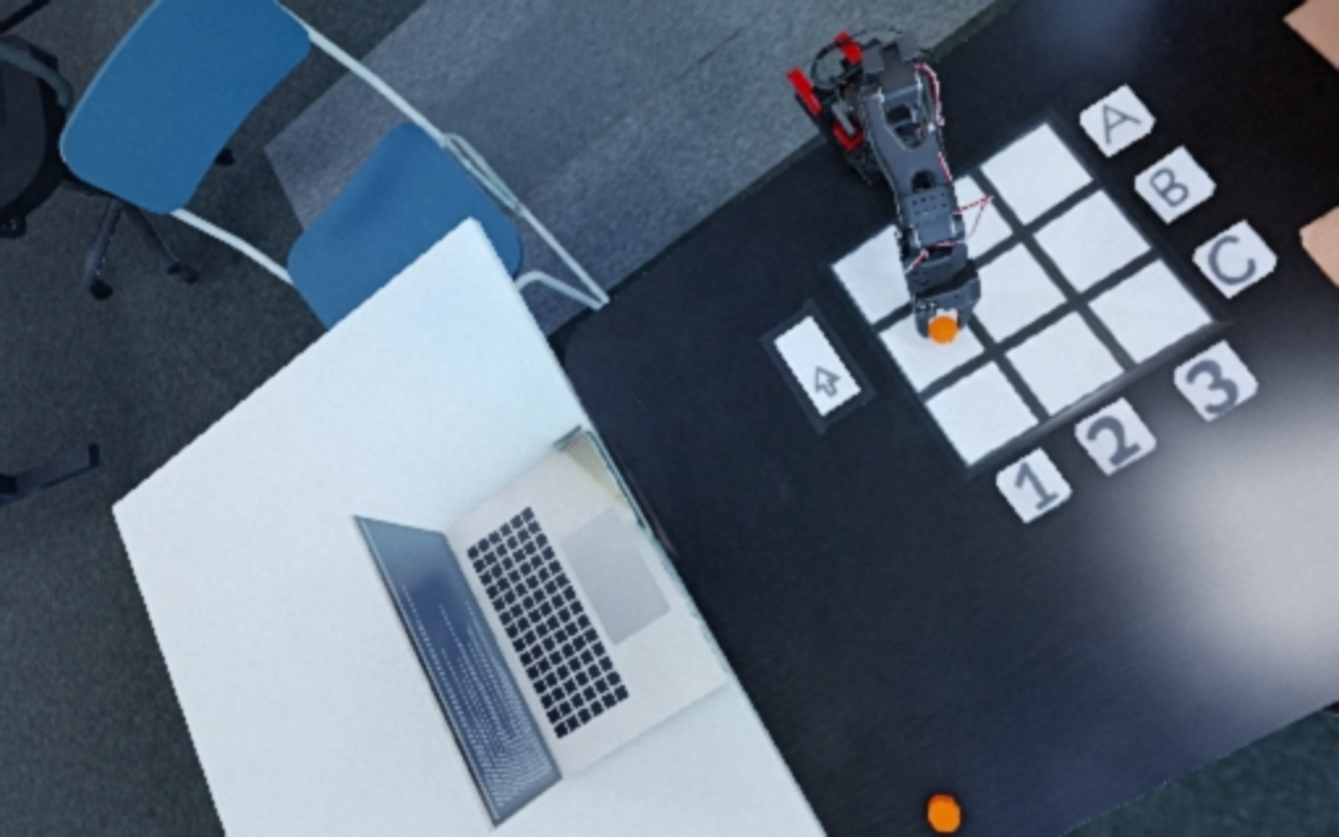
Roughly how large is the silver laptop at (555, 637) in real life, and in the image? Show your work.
True span ≈ 35.5 cm
Endpoints: (492, 497), (608, 752)
Span in the image = √((608 − 492)² + (752 − 497)²) = 280 px
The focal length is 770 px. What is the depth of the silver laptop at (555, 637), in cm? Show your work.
Depth = focal length × true span / span in the image = 770 × 35.5 / 280 = 97.6 cm
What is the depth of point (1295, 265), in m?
0.795
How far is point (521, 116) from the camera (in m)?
2.008
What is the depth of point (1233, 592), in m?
0.778
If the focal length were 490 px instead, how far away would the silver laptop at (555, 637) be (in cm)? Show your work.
Depth = focal length × true span / span in the image = 490 × 35.5 / 280 = 62.1 cm
